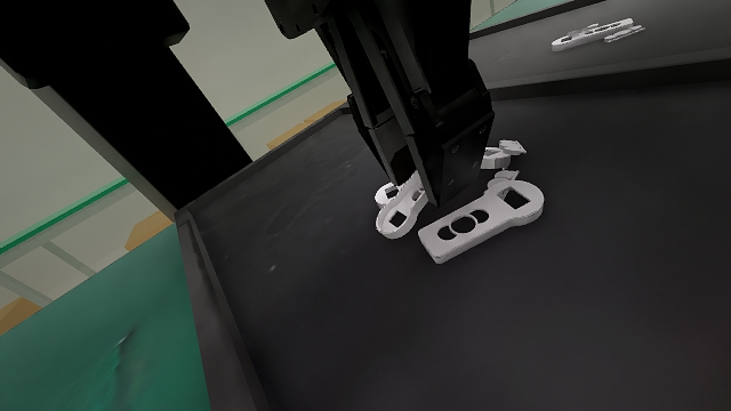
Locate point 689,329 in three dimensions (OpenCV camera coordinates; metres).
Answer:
(0.086, 0.033, 0.069)

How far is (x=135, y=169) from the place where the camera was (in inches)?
14.45

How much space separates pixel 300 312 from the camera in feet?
0.42

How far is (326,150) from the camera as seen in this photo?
0.31 meters

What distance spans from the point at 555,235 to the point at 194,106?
19.21 inches

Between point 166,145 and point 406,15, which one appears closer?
point 406,15

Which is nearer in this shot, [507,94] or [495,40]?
[507,94]

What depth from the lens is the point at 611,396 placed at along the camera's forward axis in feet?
0.21

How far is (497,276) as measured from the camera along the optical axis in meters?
0.10

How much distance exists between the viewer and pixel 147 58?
362 mm

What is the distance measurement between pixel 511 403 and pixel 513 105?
0.21 metres

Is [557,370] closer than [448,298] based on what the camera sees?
Yes

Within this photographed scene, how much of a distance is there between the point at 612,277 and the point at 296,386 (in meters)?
0.12

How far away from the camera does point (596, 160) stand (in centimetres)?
12.7

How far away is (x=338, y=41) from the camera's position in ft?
0.36

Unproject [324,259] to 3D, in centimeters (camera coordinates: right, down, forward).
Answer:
(-2.4, 3.2, 15.1)

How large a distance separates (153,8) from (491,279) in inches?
18.77
